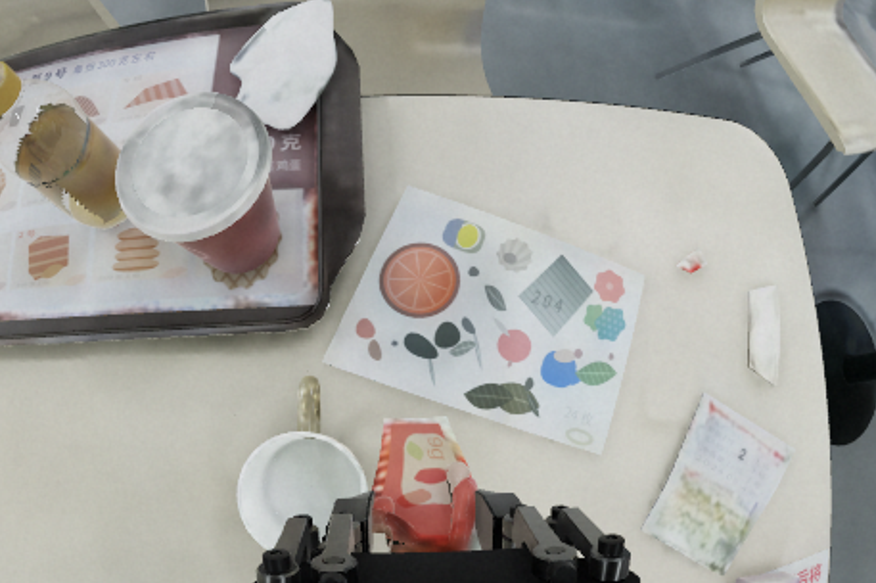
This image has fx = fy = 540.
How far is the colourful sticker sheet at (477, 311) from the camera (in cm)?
41.1
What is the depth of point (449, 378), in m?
0.378
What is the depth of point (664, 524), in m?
0.363
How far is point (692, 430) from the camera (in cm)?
37.4
